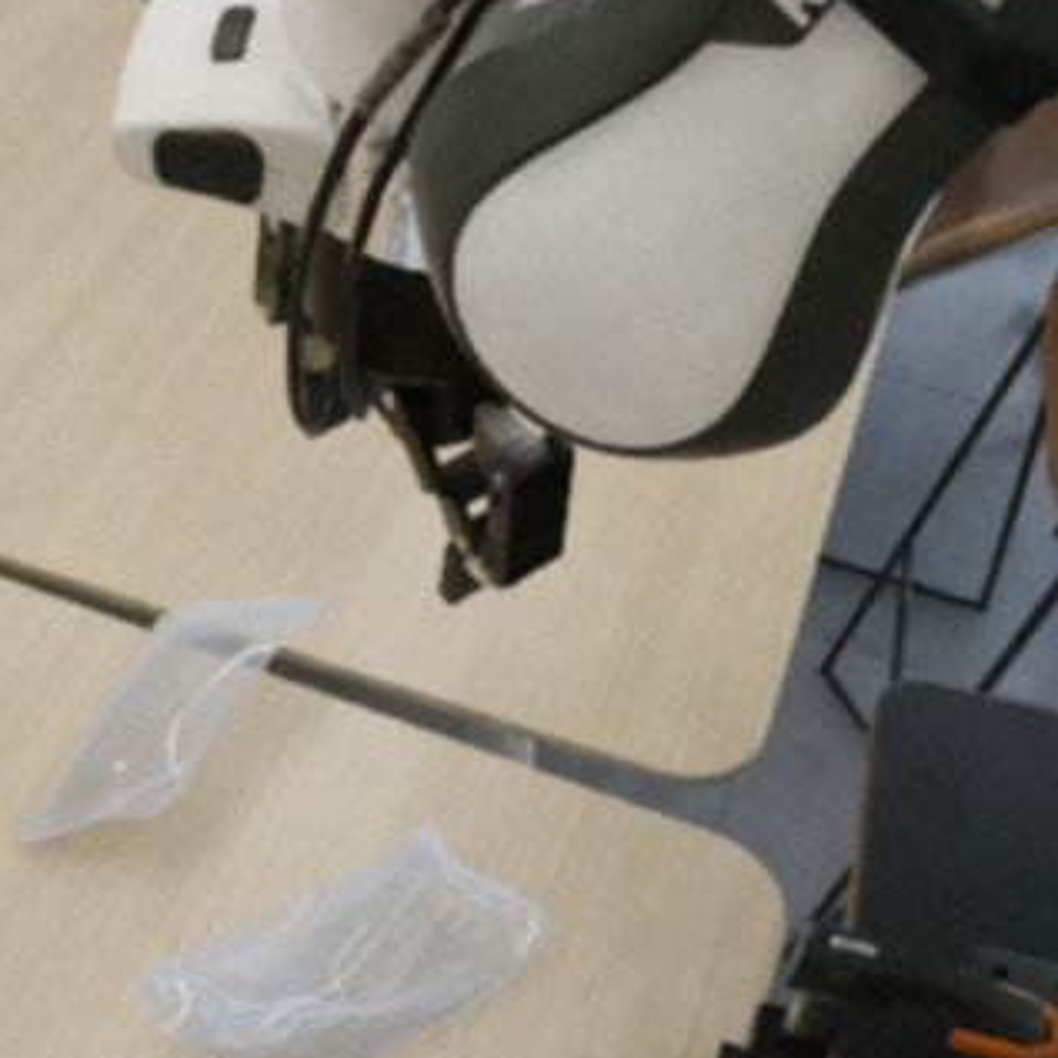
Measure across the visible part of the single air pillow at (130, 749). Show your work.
Physical size ≈ 16.2 cm
Opposite edges: (52, 837), (266, 597)
Size in the image = √((266 − 52)² + (837 − 597)²) = 322 px
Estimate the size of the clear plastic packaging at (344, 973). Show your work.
Physical size ≈ 16.5 cm
Opposite edges: (194, 1051), (506, 891)
Size in the image = √((506 − 194)² + (1051 − 891)²) = 351 px
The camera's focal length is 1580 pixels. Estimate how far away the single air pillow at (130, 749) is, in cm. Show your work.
Distance = focal length × physical size / size in the image = 1580 × 16.2 / 322 = 79.5 cm
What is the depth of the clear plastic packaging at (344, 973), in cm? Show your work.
Distance = focal length × physical size / size in the image = 1580 × 16.5 / 351 = 74.3 cm
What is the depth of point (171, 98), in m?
0.419
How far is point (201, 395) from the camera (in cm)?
98.8
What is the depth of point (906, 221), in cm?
26.9
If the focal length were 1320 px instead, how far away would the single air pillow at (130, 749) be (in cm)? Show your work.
Distance = focal length × physical size / size in the image = 1320 × 16.2 / 322 = 66.4 cm
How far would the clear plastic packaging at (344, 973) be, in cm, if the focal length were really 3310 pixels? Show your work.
Distance = focal length × physical size / size in the image = 3310 × 16.5 / 351 = 155.6 cm
